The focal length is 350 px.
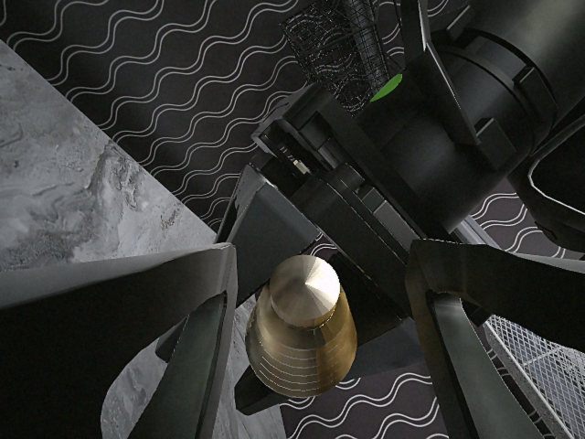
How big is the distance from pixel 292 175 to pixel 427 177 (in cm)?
4.3

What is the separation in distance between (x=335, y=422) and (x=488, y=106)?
0.530 metres

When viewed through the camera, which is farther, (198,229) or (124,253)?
(198,229)

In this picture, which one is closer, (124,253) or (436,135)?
(436,135)

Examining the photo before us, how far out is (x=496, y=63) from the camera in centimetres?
10.8

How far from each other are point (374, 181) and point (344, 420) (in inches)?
20.26

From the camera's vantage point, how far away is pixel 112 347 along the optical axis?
0.031m

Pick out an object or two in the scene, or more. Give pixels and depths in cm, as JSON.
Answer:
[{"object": "black wire basket", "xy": [307, 5], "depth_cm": 45.5}, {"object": "small gold cylinder", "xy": [321, 370], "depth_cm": 9.6}, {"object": "white mesh basket", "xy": [508, 362], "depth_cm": 39.1}]

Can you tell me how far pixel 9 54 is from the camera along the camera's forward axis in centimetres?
37.1

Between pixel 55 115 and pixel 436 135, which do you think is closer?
pixel 436 135

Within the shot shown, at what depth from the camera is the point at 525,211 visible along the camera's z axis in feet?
1.897

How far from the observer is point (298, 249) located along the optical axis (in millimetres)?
100

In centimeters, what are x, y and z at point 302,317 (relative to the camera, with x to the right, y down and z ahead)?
(0.2, 2.2, 7.9)

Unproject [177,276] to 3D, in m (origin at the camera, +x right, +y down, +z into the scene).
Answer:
(-0.016, 0.008, 0.047)

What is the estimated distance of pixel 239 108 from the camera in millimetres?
565

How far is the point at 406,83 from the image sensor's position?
0.119m

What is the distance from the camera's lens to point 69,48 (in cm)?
45.0

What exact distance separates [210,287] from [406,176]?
2.86 inches
